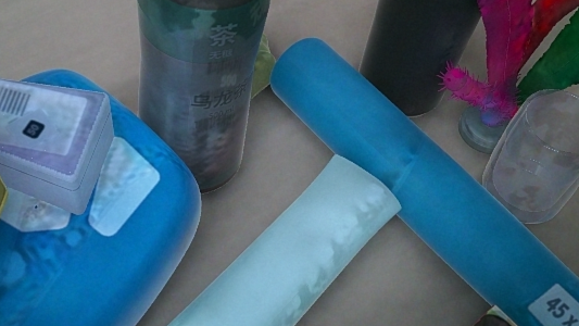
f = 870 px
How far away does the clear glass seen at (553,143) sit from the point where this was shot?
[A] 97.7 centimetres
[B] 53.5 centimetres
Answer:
B
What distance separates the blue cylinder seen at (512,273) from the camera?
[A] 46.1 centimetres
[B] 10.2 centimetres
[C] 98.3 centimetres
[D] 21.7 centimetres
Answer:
A
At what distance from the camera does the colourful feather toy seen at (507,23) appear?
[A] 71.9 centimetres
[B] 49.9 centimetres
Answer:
B
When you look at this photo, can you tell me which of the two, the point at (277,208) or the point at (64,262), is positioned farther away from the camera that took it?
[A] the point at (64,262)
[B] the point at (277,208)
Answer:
B
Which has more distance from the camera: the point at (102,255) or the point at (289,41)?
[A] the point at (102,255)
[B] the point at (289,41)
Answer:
B
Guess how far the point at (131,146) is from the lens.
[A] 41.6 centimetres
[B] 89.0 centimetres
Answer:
A
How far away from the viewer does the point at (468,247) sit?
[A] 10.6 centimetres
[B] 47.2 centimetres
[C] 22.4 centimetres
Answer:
B
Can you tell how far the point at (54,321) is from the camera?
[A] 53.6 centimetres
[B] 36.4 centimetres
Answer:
B
